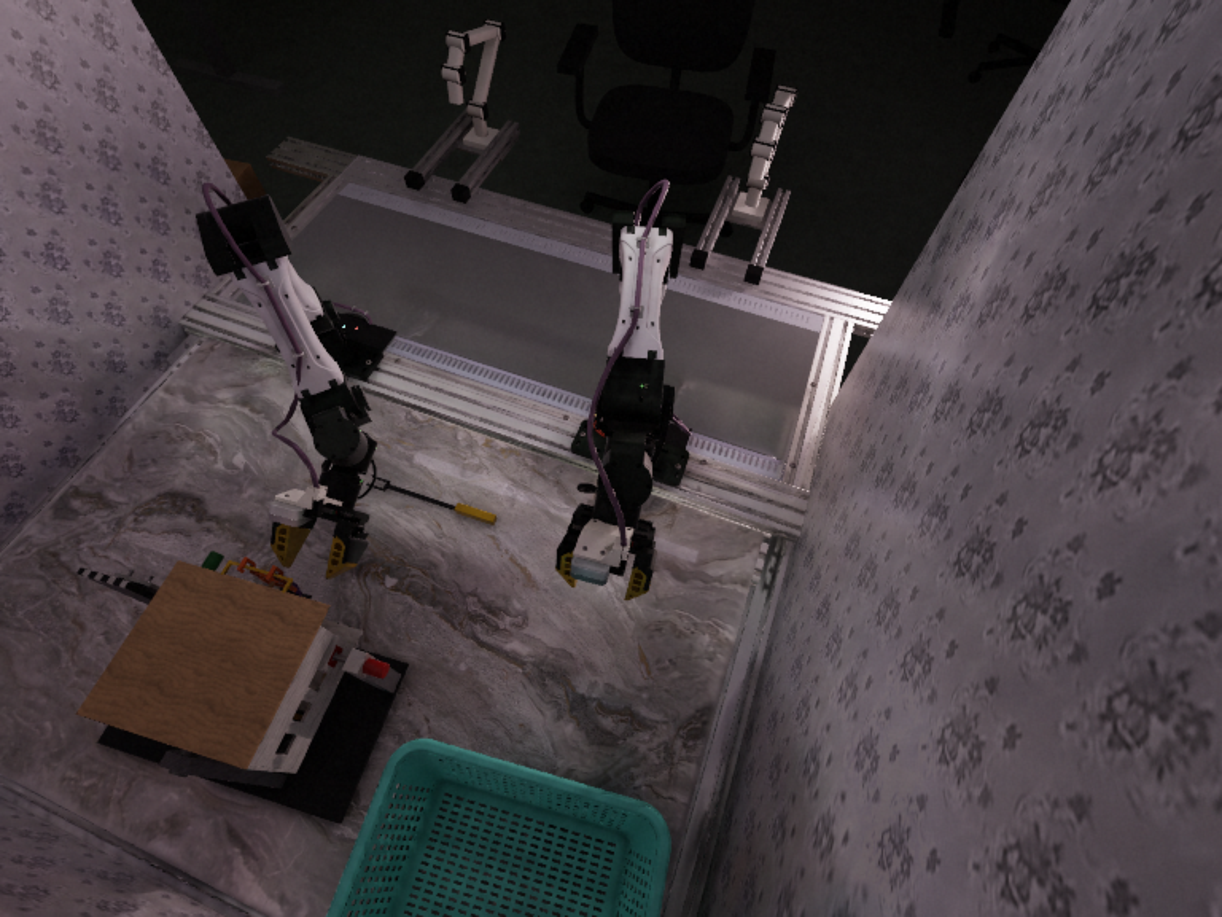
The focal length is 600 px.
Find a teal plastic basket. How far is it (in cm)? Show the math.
Position in the image: (592, 819)
Opposite edges: (361, 827), (667, 827)
Span in pixels = 667 - 361 = 306 px
Actual span ≈ 34.7 cm
Distance from the camera = focal length * actual span / span in pixels = 600 * 34.7 / 306 = 68.0 cm
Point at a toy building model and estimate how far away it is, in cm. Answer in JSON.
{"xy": [258, 643], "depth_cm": 67.8}
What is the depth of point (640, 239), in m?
0.713
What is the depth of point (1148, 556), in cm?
24.0
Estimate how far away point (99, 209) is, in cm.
98.2
